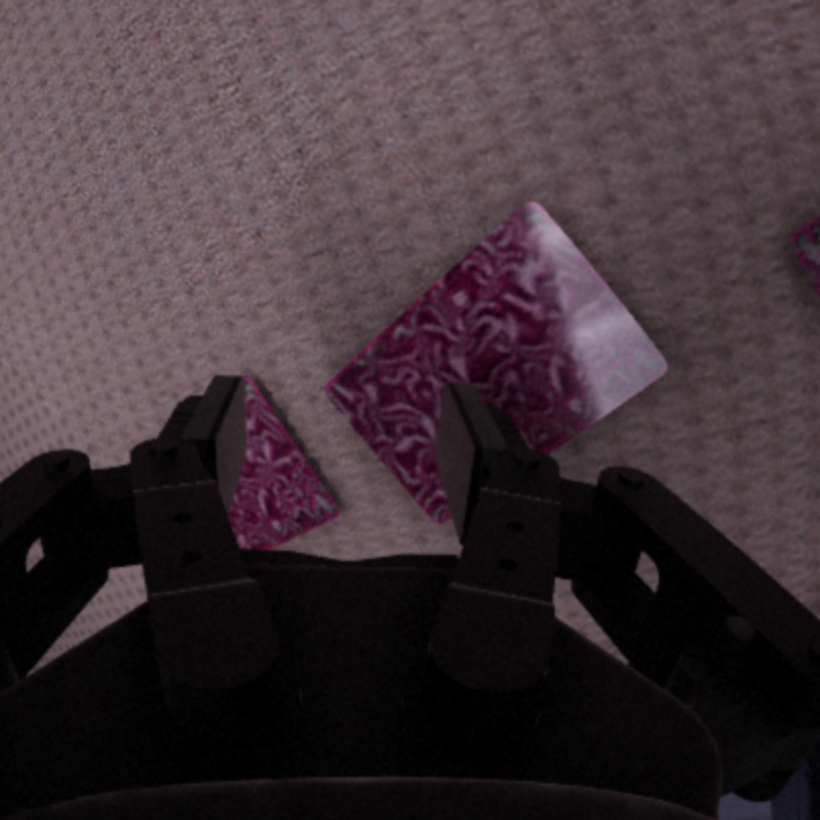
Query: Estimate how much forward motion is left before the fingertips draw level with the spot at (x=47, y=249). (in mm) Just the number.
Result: 106
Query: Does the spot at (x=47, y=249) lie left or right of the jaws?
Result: left
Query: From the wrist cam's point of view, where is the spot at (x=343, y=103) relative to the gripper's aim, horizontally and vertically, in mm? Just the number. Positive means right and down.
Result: +0, -75
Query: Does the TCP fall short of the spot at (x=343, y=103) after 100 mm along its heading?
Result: nope
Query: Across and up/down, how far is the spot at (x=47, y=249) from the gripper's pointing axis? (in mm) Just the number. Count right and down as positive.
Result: -116, -29
